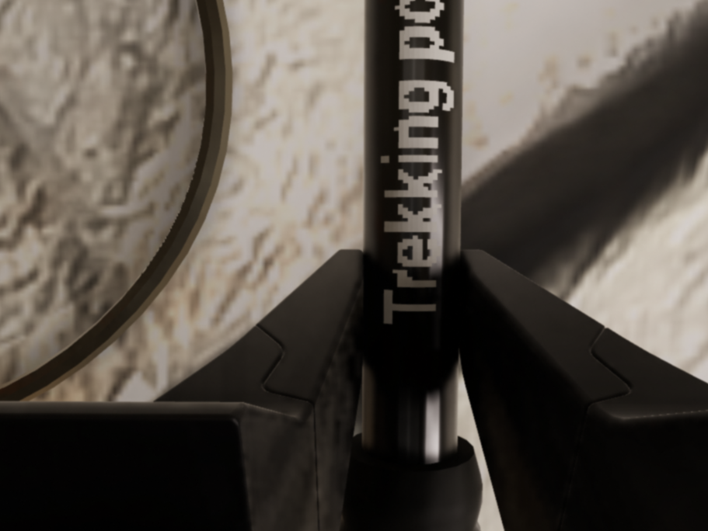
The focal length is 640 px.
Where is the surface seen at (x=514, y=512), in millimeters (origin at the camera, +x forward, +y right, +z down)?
(82, 21, 32)

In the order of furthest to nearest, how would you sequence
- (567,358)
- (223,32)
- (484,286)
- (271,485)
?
(223,32) > (484,286) > (567,358) > (271,485)

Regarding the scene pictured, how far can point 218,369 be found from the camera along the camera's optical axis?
0.07 metres

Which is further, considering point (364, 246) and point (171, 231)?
point (171, 231)

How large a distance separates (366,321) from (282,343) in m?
0.03

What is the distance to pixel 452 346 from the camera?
4.01 inches

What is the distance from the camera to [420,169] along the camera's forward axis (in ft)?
0.32

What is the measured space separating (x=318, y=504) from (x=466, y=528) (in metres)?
0.04

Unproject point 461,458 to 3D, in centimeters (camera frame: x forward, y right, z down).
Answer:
(10.3, 1.7, 3.1)

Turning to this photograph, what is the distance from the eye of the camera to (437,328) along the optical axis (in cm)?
9.9

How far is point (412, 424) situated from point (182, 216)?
0.264 feet

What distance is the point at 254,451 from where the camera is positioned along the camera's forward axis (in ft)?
0.13

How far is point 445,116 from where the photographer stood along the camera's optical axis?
98 mm

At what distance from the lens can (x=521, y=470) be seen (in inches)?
3.10

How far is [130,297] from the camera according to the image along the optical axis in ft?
0.50

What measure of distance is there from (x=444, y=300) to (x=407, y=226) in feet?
0.04

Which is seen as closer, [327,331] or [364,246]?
[327,331]
